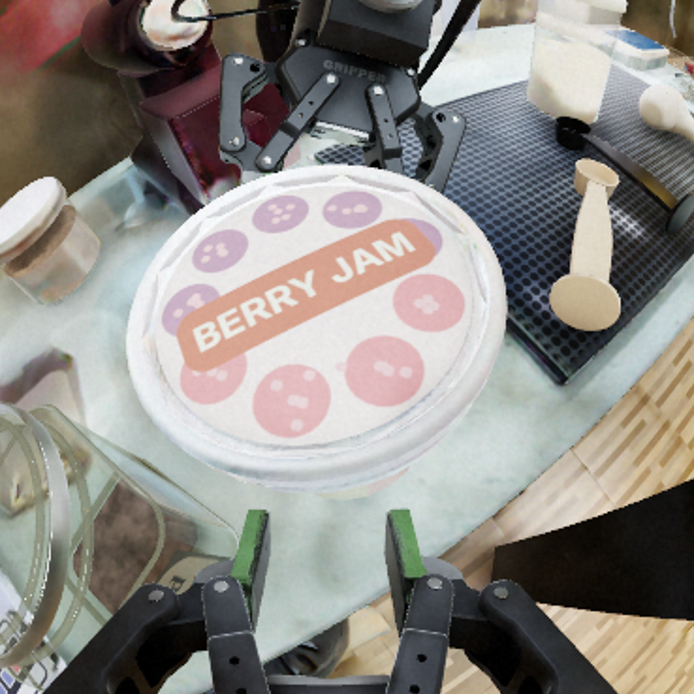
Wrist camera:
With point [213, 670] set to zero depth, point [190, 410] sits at five centimetres.
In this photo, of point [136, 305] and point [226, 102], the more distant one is point [226, 102].
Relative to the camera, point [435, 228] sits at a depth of fifteen centimetres.
